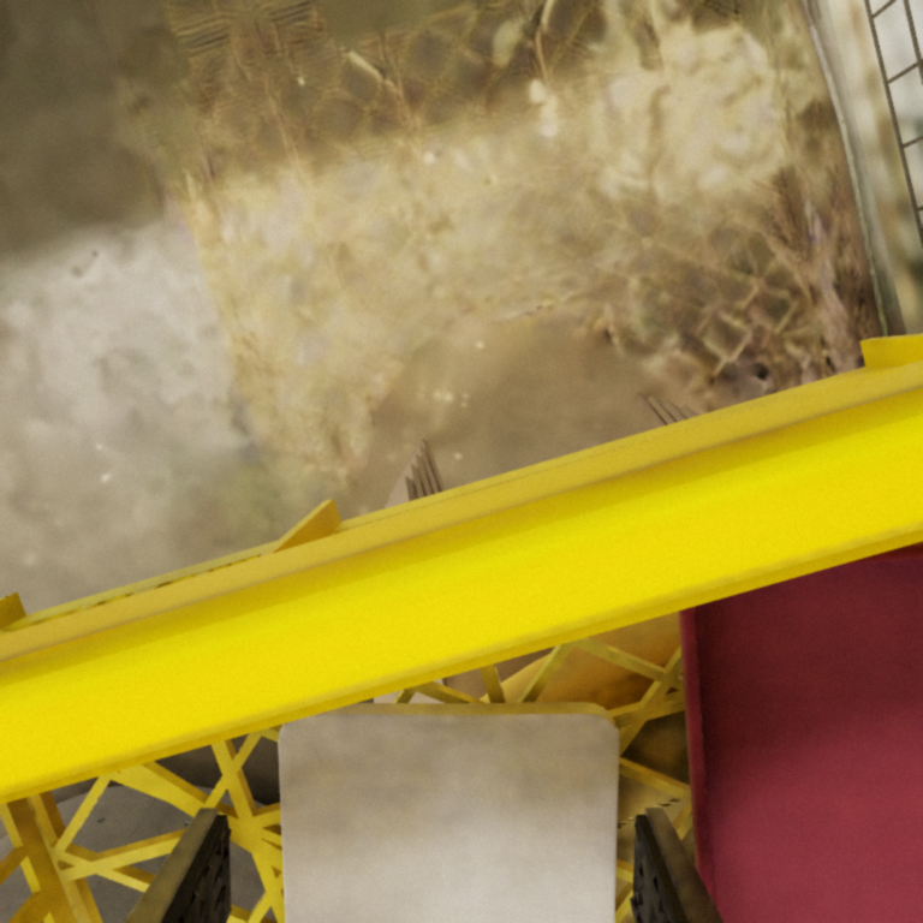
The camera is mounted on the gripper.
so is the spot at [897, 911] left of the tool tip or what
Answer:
no
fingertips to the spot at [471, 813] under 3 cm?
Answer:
yes
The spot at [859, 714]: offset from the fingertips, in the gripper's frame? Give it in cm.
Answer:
right: 9.3 cm; up: 2.8 cm; forward: 1.0 cm
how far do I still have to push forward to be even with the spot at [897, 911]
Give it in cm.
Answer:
1.0 cm
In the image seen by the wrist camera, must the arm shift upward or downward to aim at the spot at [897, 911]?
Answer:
down
